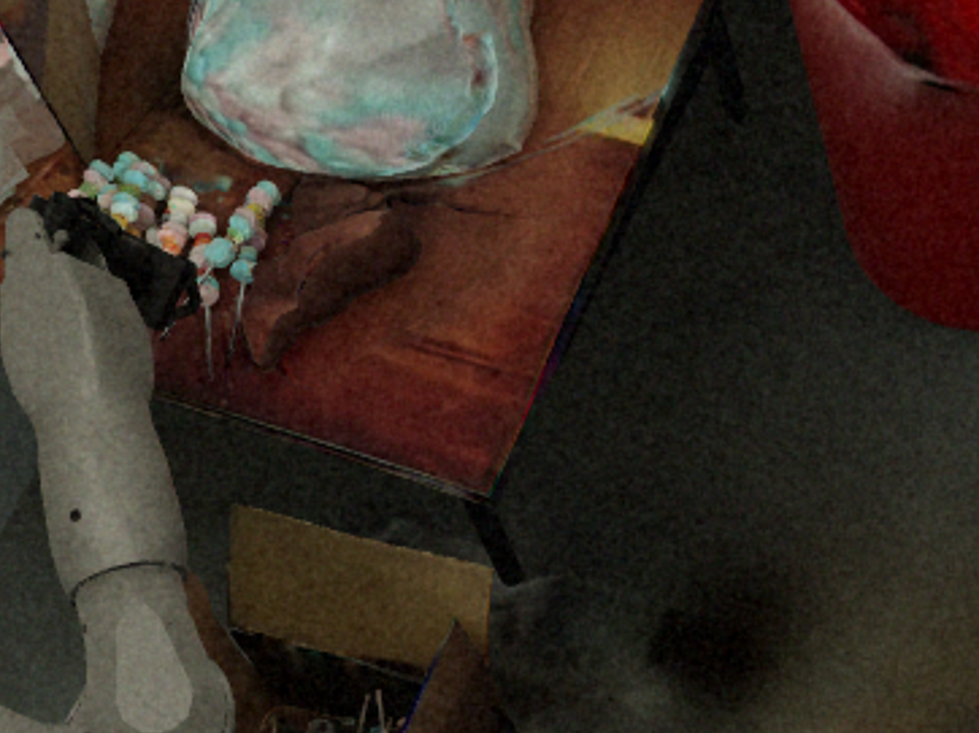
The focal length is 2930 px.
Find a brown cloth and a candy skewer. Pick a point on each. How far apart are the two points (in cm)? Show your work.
Brown cloth: pixel (331, 242), depth ≈ 263.2 cm
Candy skewer: pixel (260, 198), depth ≈ 271.1 cm
Offset across the image ≈ 8.1 cm
Depth offset = 271.1 − 263.2 = 7.9 cm
Distance = √(offset across the image² + depth offset²) = √(8.1² + 7.9²) = 11.3 cm
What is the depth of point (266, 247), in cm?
273.9
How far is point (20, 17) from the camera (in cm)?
267.6
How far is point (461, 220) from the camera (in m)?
2.70
